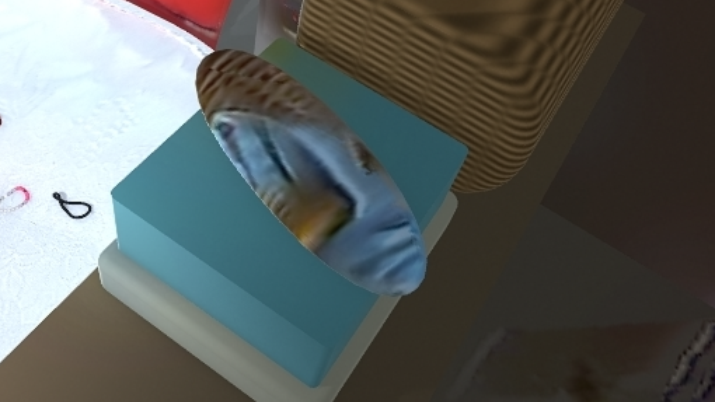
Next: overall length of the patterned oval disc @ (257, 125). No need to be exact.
Roughly 39 cm.
